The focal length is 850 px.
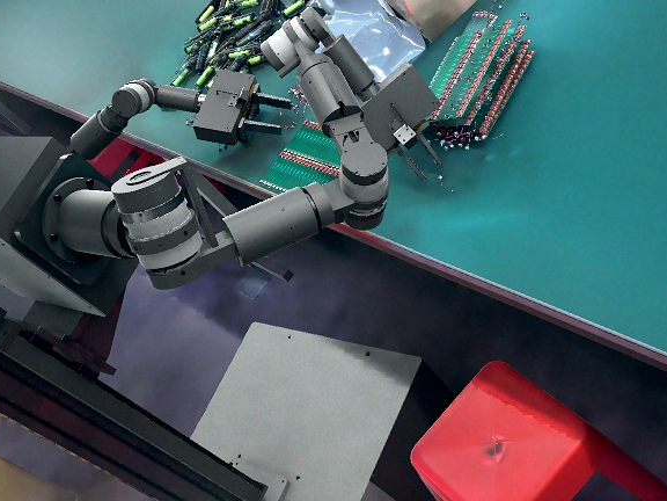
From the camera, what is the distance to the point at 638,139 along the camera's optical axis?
50.06 inches

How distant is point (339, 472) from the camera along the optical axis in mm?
1787

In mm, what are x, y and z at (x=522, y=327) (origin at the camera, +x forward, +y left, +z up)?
(2143, -477, -194)

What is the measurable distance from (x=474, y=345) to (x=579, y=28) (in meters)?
0.95

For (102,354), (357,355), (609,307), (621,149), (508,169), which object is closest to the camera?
(609,307)

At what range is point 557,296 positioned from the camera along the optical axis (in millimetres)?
1191

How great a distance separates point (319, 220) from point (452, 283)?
118.4cm

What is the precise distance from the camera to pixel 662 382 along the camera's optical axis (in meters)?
1.87

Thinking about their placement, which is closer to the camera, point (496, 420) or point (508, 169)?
point (508, 169)

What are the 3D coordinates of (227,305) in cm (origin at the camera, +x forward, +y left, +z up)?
(280.3, 34.7, -18.0)

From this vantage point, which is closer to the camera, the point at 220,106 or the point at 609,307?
the point at 609,307

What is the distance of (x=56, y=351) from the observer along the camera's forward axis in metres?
1.41

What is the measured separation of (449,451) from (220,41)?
116.8 cm

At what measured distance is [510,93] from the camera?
146.2cm

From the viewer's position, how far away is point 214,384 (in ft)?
8.60

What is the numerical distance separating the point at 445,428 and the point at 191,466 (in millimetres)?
497

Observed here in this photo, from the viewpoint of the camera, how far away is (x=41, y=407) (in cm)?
142.8

